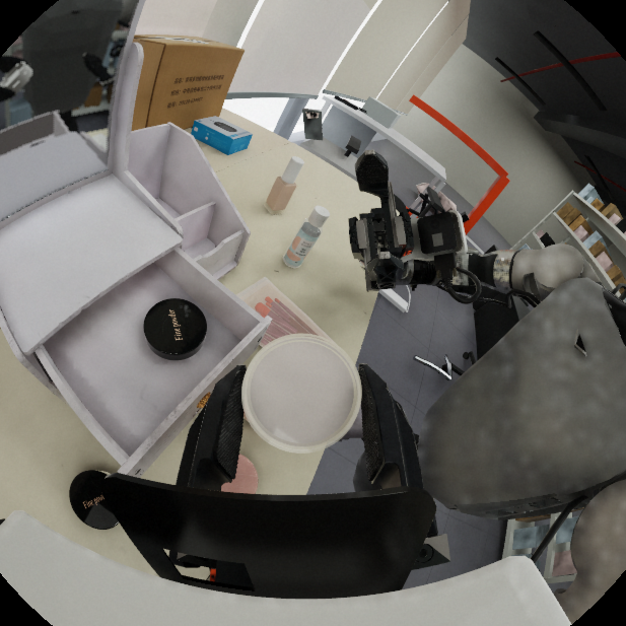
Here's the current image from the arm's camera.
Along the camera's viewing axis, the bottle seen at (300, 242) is 38.0 centimeters out.
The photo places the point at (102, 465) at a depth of 17.5 centimeters.
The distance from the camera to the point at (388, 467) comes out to 8.1 centimeters.
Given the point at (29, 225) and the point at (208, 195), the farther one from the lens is the point at (208, 195).
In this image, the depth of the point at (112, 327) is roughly 18.3 centimeters.
